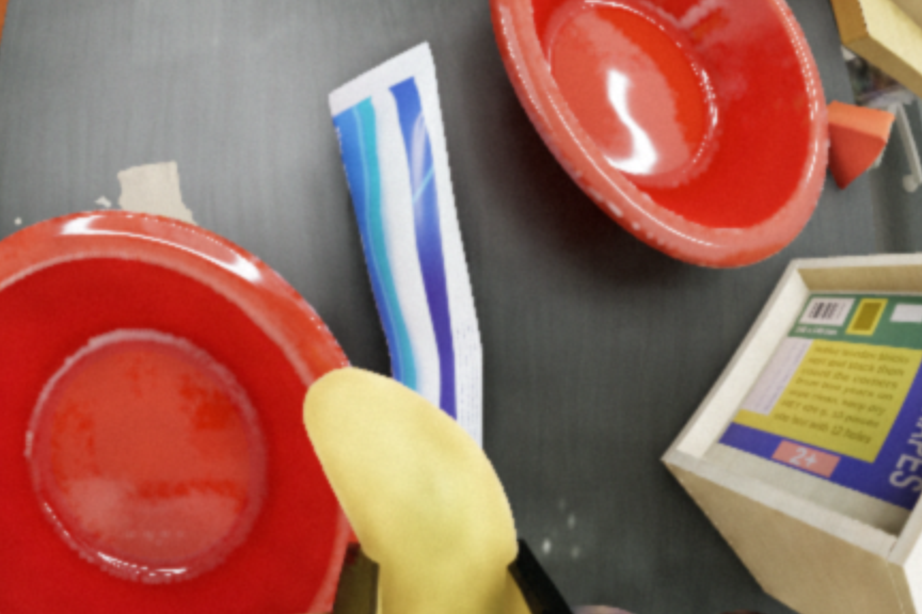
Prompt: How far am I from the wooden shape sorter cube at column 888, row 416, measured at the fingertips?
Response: approx 19.0 cm

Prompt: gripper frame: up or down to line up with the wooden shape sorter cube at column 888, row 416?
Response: You'd move up.

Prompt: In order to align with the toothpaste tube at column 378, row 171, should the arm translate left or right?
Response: Left, that's it.

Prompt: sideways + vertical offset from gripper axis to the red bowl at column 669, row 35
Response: Go 13.3 cm to the right and 20.4 cm up.

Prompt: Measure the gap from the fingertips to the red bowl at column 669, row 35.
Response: Around 27.4 cm to the red bowl at column 669, row 35.

